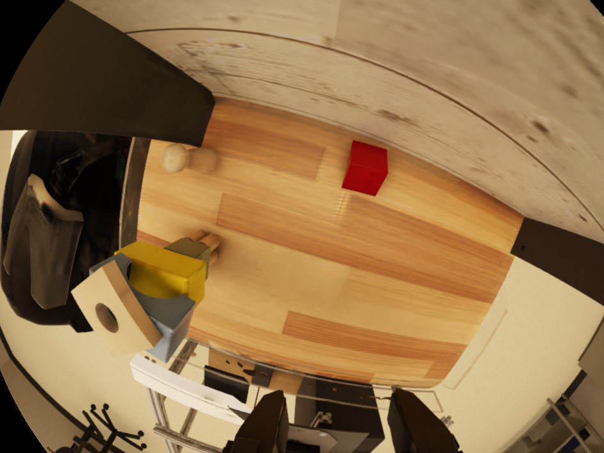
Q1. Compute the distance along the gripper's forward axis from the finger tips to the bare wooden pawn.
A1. 3.3 centimeters

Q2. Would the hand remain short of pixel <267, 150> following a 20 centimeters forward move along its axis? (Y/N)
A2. N

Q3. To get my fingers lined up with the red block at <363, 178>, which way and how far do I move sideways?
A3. right 2.1 centimeters

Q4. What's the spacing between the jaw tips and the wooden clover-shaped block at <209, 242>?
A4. 15.2 centimeters

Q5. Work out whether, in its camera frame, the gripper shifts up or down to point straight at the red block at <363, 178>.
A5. up

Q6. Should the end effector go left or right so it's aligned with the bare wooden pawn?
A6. left

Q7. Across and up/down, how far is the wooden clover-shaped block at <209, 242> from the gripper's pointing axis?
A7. left 10.1 centimeters / up 7.8 centimeters

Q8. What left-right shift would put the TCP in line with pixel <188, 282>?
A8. left 8.5 centimeters

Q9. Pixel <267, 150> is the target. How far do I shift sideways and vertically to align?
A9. left 5.5 centimeters / up 15.1 centimeters

